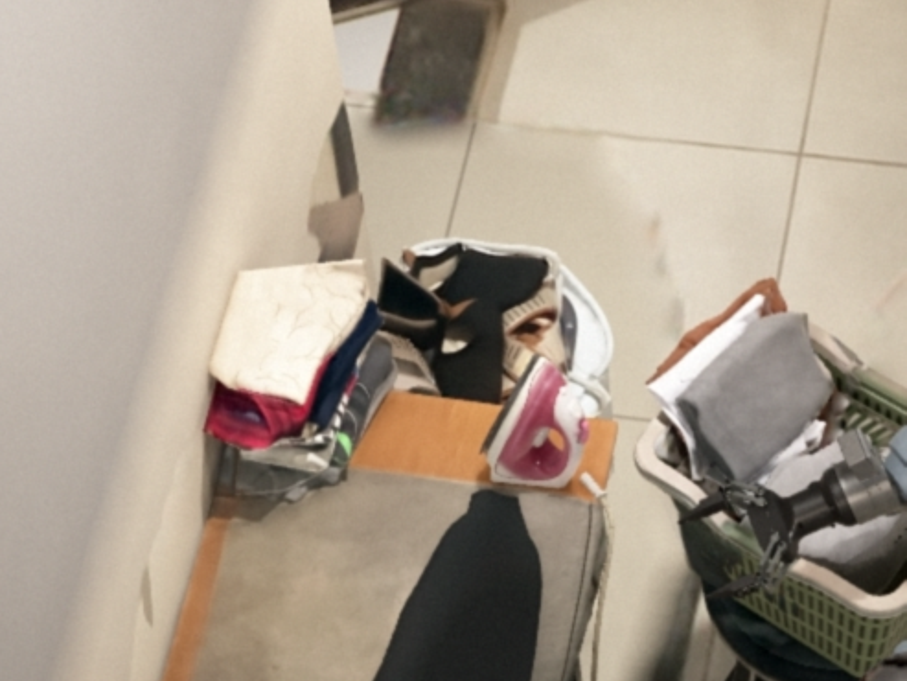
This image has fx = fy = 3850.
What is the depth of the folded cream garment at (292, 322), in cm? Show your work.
Physical size ≈ 14.9 cm
Endpoints: (226, 302), (345, 339)
Apparent size = √((345 - 226)² + (339 - 302)²) = 125 px
Distance = focal length · physical size / apparent size = 3850 · 14.9 / 125 = 458.9 cm
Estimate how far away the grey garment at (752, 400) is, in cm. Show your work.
Physical size ≈ 19.9 cm
Endpoints: (697, 456), (809, 344)
Apparent size = √((809 - 697)² + (456 - 344)²) = 158 px
Distance = focal length · physical size / apparent size = 3850 · 19.9 / 158 = 484.9 cm
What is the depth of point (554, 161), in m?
6.027
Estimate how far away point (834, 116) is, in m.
6.016
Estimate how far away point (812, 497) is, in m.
4.323
